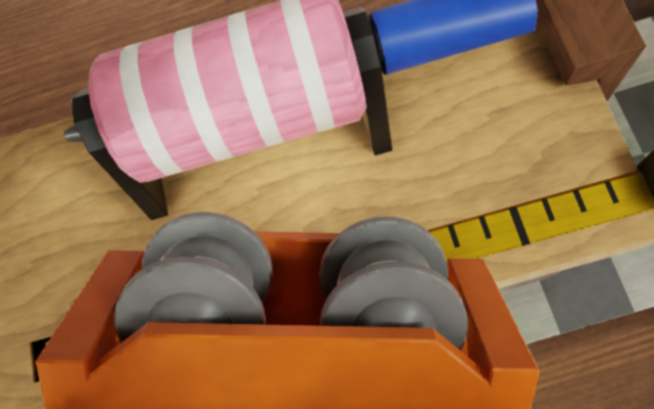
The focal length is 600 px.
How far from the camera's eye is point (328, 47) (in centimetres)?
12.2

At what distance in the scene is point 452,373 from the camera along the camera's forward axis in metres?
0.072

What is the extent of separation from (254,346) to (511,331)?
0.034 metres

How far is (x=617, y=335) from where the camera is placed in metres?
0.243

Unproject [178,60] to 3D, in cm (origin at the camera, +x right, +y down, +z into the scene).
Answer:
(-3.1, -3.0, 12.4)

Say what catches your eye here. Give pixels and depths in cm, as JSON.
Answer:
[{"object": "roll", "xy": [302, 87], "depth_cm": 12.4}]

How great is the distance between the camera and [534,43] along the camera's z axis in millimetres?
162

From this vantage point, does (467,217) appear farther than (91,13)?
No

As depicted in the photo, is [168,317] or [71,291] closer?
[168,317]

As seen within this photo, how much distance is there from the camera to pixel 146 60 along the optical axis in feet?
0.411

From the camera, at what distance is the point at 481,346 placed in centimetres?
7.6

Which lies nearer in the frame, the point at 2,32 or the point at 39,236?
the point at 39,236

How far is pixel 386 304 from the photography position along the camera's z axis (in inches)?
2.93

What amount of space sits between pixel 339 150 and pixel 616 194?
70mm

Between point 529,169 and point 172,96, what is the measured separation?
89 millimetres

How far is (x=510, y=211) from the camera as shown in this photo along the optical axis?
150 millimetres

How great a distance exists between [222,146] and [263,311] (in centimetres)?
6.2

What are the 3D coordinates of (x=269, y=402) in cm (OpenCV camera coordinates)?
(-0.7, 2.4, 7.4)
